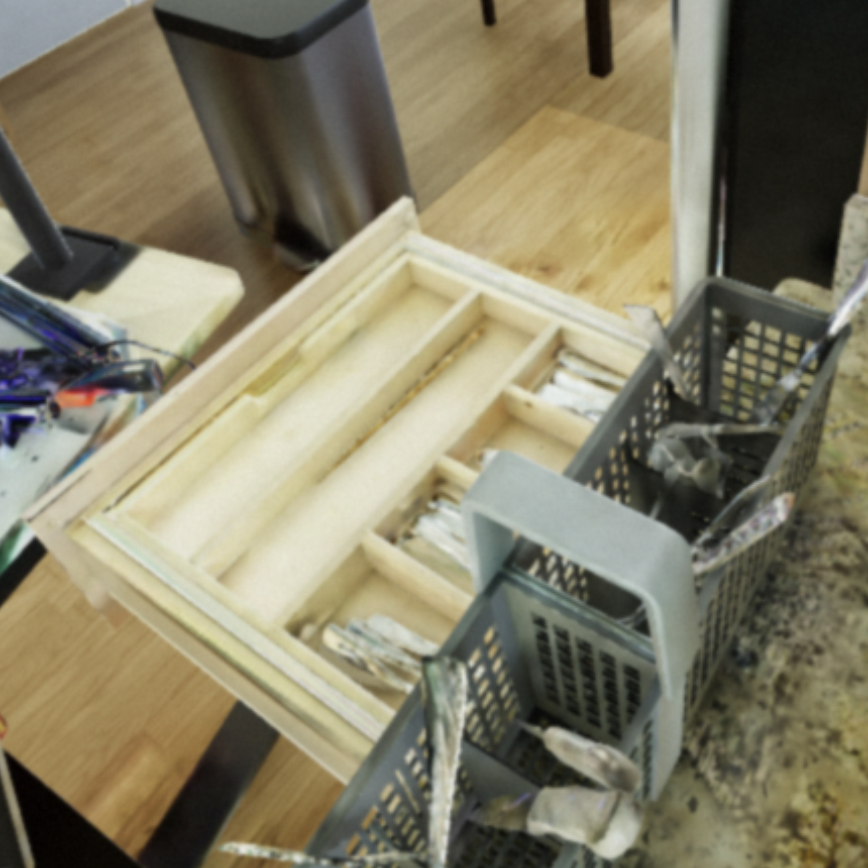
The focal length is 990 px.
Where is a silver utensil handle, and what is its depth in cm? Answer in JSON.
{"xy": [866, 283], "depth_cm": 56.0}
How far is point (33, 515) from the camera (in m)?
0.80
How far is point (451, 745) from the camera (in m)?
0.44
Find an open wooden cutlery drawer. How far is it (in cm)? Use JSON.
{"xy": [229, 459], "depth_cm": 90.0}
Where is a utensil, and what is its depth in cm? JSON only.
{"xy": [622, 770], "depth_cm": 36.2}
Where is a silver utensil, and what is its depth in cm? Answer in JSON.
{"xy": [731, 544], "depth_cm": 46.4}
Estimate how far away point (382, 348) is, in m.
0.98
